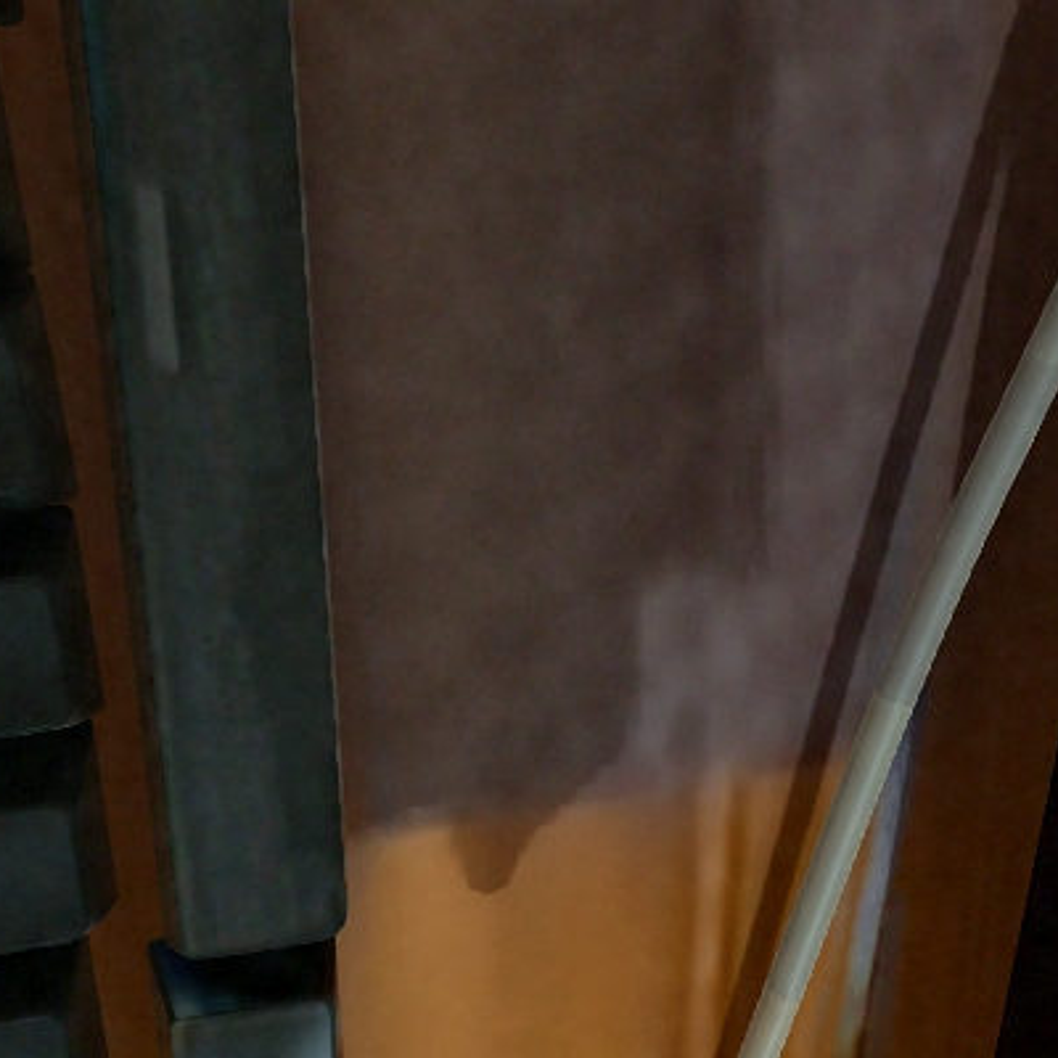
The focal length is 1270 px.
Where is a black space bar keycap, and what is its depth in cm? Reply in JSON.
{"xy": [175, 70], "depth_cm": 9.1}
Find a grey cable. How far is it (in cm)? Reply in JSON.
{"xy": [948, 562], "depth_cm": 12.4}
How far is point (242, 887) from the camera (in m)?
0.109
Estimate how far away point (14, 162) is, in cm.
9.7
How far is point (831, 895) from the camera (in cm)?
13.5
